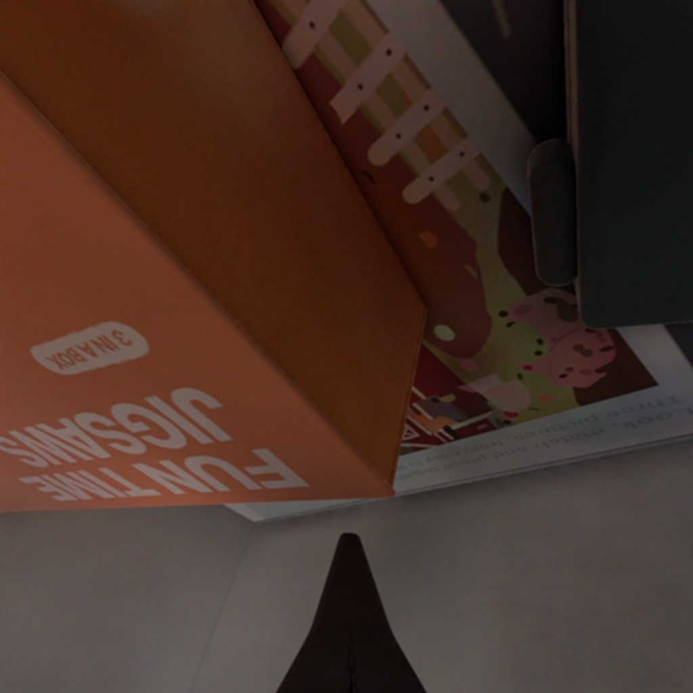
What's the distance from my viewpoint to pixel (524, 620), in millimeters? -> 147
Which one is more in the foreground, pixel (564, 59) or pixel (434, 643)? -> pixel (564, 59)
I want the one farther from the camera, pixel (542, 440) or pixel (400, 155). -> pixel (542, 440)
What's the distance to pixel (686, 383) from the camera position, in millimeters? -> 125
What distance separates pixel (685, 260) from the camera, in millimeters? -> 74
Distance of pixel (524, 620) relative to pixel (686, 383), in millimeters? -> 91
